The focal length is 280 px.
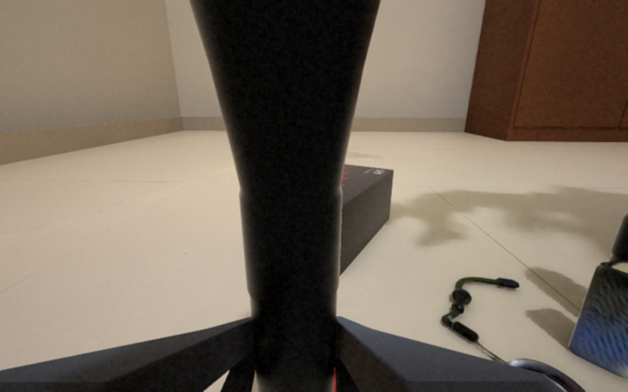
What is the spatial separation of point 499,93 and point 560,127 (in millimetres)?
357

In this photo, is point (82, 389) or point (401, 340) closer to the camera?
point (82, 389)

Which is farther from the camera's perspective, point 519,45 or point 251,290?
point 519,45

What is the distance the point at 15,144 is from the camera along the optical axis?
0.973 meters

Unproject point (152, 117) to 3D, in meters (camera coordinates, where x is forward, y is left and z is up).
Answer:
(1.751, 1.001, 0.489)

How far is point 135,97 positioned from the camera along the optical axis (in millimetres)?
1592

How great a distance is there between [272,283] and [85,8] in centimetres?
177.4

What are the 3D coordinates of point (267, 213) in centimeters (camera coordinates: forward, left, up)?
(6.7, 1.1, -0.4)

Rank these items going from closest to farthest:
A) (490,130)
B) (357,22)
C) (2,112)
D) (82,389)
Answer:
(82,389)
(357,22)
(2,112)
(490,130)

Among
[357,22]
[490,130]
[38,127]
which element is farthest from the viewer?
[490,130]

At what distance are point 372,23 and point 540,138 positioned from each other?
193.0 centimetres

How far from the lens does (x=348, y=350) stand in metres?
0.068

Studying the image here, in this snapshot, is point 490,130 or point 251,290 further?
point 490,130

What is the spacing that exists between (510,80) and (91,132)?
2105 millimetres

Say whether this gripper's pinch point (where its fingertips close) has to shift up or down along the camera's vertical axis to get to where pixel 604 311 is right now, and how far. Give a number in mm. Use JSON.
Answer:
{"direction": "down", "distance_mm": 36}

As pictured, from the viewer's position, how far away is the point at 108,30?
1389 mm

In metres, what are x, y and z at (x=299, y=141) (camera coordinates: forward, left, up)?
(0.060, 0.003, 0.012)

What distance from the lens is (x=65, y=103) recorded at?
1.166 meters

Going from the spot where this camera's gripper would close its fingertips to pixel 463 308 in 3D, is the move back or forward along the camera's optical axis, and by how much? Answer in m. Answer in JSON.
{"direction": "forward", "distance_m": 0.171}

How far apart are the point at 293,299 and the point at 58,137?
148.8 centimetres

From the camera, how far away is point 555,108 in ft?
4.806

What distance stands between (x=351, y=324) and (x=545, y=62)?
188.1cm

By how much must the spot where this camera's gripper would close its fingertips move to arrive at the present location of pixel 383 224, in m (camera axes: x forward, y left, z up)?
(0.375, -0.125, 0.001)

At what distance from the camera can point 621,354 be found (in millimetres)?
209

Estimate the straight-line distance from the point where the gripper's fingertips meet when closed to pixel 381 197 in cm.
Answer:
35.6

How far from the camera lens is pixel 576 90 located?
1434mm

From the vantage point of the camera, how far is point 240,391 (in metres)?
0.082
